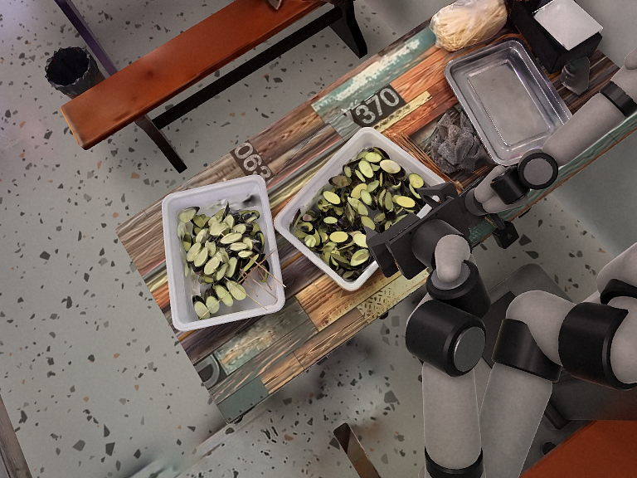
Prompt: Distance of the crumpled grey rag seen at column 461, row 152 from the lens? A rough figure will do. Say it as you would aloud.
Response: One hundred sixteen centimetres

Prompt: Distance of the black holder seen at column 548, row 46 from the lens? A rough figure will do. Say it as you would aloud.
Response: One hundred twenty centimetres

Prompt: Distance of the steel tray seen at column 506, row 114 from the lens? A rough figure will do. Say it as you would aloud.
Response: One hundred twenty-two centimetres

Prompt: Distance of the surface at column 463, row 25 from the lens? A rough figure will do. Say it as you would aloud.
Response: One hundred twenty-five centimetres

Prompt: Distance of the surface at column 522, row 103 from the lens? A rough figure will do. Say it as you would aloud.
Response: One hundred twenty-three centimetres

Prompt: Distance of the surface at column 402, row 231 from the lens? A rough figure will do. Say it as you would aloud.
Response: Sixty-four centimetres

